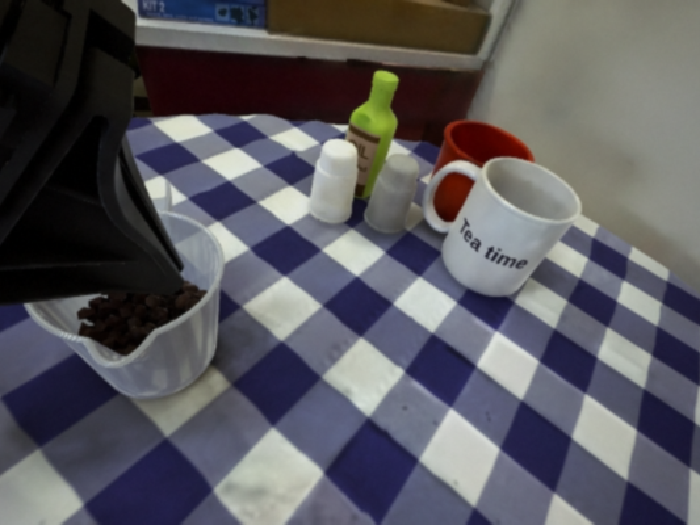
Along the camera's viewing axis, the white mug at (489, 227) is 28.4 cm out.
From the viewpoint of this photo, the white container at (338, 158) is 31.0 cm away.
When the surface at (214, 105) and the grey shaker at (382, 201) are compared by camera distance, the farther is the surface at (214, 105).
